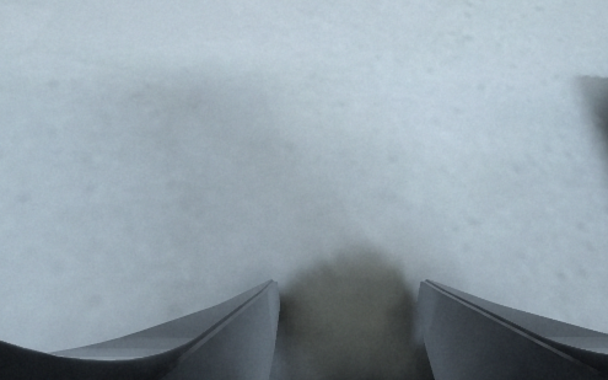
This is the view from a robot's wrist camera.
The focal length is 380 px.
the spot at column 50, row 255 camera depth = 128 mm.
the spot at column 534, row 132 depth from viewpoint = 155 mm.
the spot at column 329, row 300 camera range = 124 mm.
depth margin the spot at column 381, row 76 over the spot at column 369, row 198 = 26 mm.
